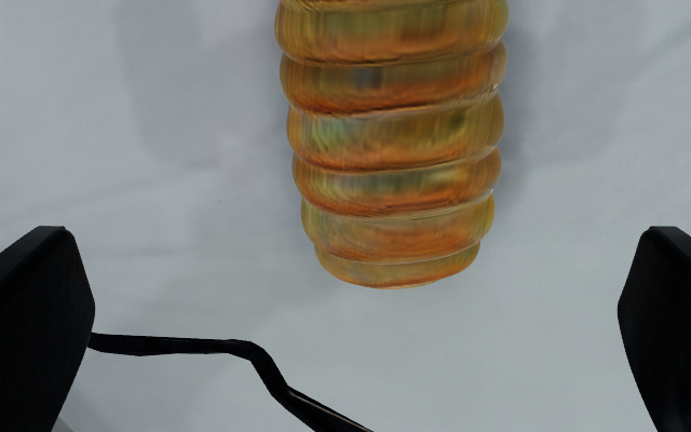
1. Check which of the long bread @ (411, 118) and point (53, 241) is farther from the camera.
long bread @ (411, 118)
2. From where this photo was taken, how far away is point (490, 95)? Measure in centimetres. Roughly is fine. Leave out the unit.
17
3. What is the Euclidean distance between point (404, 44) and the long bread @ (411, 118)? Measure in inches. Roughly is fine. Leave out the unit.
1
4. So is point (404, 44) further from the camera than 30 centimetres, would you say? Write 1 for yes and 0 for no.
0
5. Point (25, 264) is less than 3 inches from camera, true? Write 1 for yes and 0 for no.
0
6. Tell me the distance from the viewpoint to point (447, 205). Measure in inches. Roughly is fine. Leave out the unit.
7
